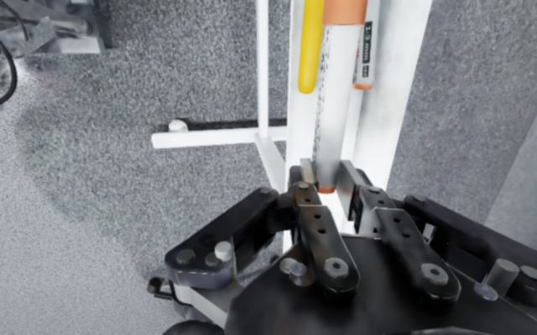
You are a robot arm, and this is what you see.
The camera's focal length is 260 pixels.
**Give me the in-plane correction for aiming the gripper at the yellow marker @ (x=310, y=54). No need to be exact.**
Left: 1 centimetre, up: 7 centimetres

**Would the yellow marker @ (x=310, y=54) remain out ahead of the end effector after it moves 9 centimetres forward? (yes/no)**
No

